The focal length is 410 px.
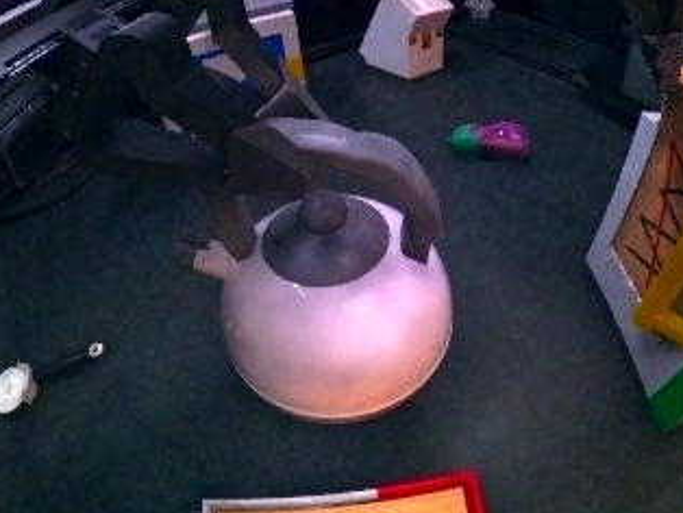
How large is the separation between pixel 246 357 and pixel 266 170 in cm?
9.2

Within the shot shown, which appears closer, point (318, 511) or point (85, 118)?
point (85, 118)

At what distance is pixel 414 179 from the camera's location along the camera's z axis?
145 millimetres

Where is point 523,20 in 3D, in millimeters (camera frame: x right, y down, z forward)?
(360, -455, 657)

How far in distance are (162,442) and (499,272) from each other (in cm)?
26.4

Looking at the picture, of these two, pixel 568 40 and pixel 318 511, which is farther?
pixel 568 40

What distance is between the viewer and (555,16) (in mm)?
636

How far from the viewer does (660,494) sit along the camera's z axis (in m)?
0.167

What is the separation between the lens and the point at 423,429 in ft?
0.736

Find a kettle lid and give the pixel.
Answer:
(338, 255)

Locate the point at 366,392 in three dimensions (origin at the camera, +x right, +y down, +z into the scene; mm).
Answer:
(11, 59, 171)

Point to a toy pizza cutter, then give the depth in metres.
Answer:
(9, 396), 0.237 metres

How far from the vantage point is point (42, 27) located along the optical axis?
0.079m

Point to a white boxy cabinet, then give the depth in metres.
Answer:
(671,390), 0.178 metres

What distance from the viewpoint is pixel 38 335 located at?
0.289 meters

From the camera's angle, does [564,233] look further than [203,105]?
Yes

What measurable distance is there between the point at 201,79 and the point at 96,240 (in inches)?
13.09

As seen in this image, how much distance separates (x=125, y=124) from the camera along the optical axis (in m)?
0.122

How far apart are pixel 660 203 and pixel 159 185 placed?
44.8cm

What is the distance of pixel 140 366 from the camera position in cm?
26.7
